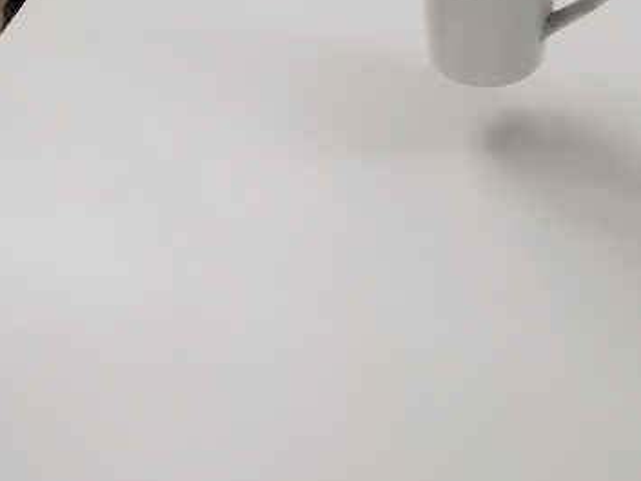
Q1. From the camera, how far is the point at (78,153)?
A1. about 1.126 m

Q2. how far away is the point at (511,236) from the camera in this shot
A2. about 1.053 m

Q3. The point at (184,78) vs the point at (578,449): is the first one farther from the camera? Yes or no?
A3. yes

Q4. Is the point at (242,53) out past 0.49 m from the camera? Yes or no?
A4. yes

Q5. Now find how far the point at (578,449) is from the point at (581,472).
A5. about 0.014 m

Q6. What's the z-distance of the point at (420,84) from the camera?
A6. about 1.144 m

